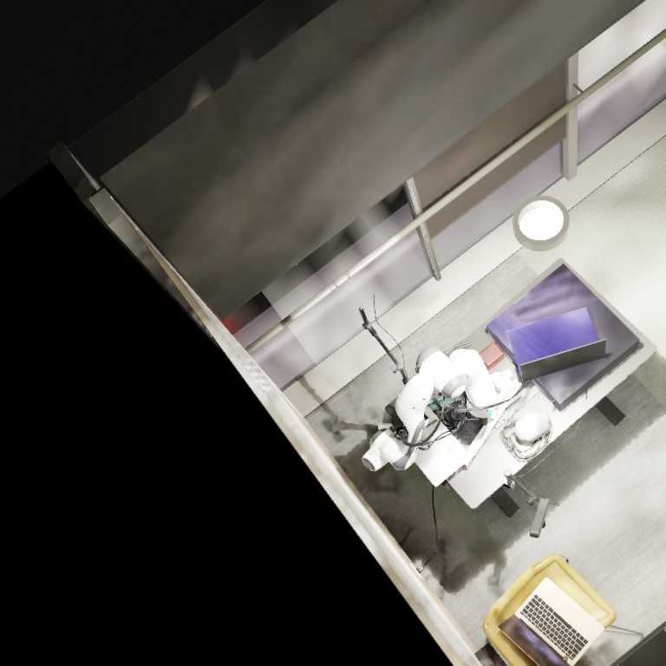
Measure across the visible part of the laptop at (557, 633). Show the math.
Real span ≈ 30.5 cm
Edges: (523, 603), (581, 655)
Span in the image = sqrt((581 - 523)^2 + (655 - 603)^2) = 78 px
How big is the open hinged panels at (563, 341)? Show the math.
Real span ≈ 35.6 cm
Edges: (514, 357), (595, 332)
Span in the image = sqrt((595 - 514)^2 + (357 - 332)^2) = 85 px
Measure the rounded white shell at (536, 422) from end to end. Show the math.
Real span ≈ 16.2 cm
Edges: (516, 436), (548, 415)
Span in the image = sqrt((548 - 516)^2 + (436 - 415)^2) = 38 px
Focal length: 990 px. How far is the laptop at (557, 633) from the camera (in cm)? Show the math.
Depth = focal length * real span / span in the image = 990 * 30.5 / 78 = 387.1 cm
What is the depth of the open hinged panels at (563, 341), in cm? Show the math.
Depth = focal length * real span / span in the image = 990 * 35.6 / 85 = 414.6 cm
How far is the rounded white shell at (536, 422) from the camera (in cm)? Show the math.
Depth = focal length * real span / span in the image = 990 * 16.2 / 38 = 422.1 cm
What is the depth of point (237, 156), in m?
3.489
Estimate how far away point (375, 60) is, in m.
3.551
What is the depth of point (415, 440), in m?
3.763
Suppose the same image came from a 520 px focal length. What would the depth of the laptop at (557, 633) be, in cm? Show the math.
Depth = focal length * real span / span in the image = 520 * 30.5 / 78 = 203.3 cm
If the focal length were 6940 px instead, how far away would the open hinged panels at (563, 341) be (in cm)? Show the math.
Depth = focal length * real span / span in the image = 6940 * 35.6 / 85 = 2906.6 cm
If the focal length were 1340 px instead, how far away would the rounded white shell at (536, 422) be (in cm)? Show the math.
Depth = focal length * real span / span in the image = 1340 * 16.2 / 38 = 571.3 cm
